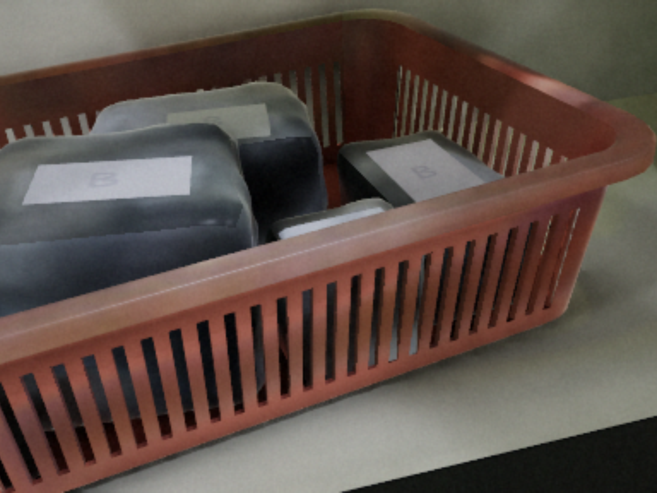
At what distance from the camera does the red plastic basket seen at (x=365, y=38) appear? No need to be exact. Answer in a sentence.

The depth is 52 cm.

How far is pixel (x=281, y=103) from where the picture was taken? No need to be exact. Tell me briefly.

Roughly 41 cm from the viewpoint.

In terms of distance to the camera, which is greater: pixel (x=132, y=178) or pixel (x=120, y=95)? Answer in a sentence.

I'd go with pixel (x=120, y=95).

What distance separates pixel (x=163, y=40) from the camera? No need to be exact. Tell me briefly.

Depth: 52 cm.

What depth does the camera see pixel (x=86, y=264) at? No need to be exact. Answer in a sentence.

The depth is 29 cm.

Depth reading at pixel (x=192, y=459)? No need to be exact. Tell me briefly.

Looks like 33 cm.

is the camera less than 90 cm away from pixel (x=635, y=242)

yes

